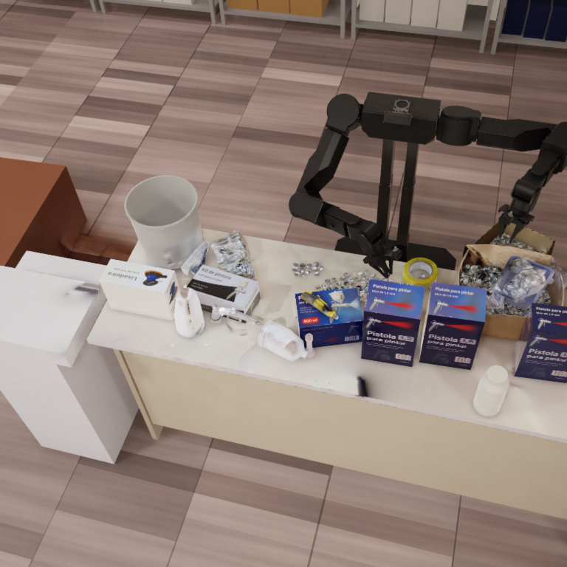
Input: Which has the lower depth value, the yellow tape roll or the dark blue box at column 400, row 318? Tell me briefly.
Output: the dark blue box
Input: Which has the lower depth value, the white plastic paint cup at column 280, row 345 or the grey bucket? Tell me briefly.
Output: the white plastic paint cup
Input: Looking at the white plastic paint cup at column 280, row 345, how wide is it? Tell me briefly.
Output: My estimate is 0.09 m.
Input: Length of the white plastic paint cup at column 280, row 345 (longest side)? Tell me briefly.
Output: That's around 0.13 m.
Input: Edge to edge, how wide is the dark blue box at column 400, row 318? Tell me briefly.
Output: About 0.17 m across.
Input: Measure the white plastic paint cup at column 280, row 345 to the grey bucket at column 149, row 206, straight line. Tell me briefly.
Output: About 0.79 m.
